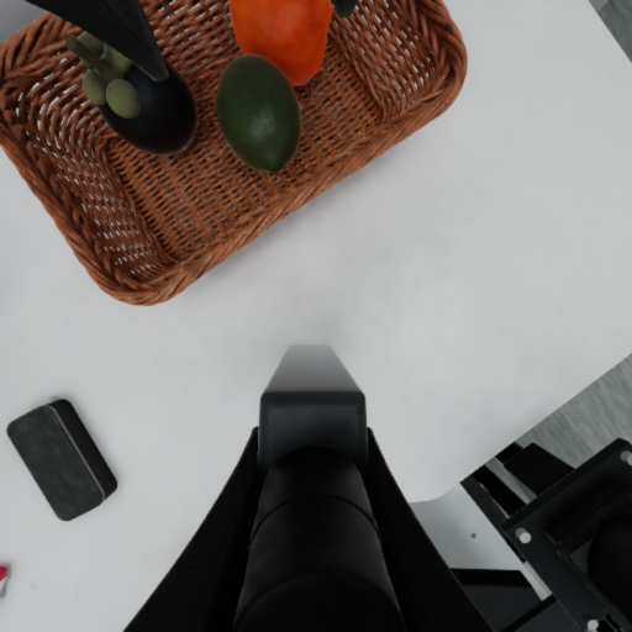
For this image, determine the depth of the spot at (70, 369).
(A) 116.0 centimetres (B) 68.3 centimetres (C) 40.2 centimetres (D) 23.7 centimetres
D
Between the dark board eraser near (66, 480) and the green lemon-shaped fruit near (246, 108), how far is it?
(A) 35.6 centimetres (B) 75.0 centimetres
A
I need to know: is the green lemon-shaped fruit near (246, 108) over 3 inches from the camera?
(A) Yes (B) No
A
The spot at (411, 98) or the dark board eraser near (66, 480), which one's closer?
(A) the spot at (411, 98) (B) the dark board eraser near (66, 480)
A
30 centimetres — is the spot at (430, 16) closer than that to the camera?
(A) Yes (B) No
A
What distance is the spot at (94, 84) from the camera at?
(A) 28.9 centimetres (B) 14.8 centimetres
B
